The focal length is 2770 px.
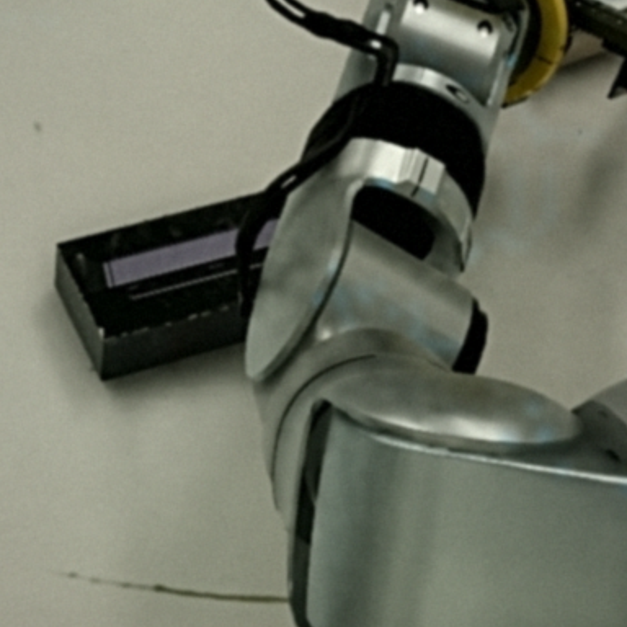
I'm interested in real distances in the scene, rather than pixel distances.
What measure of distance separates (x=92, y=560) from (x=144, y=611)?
29mm

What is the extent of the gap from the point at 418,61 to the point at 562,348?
175mm

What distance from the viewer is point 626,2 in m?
1.23

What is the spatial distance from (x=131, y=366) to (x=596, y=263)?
206mm

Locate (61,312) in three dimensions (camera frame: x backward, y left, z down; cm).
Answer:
(-111.2, 10.1, 0.0)

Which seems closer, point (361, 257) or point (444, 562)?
point (444, 562)

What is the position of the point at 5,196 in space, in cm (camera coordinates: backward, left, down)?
(-114.9, 12.8, -4.8)

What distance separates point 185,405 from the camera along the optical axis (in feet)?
3.57

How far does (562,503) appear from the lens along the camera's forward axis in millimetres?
722

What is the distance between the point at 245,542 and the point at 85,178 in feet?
0.64

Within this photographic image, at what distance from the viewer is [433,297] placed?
3.014 feet

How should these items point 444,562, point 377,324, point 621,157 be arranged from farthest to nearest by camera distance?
point 621,157 → point 377,324 → point 444,562

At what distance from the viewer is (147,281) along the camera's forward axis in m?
1.09

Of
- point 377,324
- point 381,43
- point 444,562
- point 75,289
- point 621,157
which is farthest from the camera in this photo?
point 621,157

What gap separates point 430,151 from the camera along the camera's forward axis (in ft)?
3.16

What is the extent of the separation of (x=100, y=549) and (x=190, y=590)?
38 mm

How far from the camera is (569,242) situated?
45.83 inches

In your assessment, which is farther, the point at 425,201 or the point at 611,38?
the point at 611,38

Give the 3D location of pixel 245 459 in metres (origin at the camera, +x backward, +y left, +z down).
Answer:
(-1.074, 0.026, 0.057)

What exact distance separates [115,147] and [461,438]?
0.48 meters

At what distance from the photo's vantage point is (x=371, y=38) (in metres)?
0.99

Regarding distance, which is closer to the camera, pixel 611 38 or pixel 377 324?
pixel 377 324

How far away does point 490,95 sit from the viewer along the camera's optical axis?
1.01m
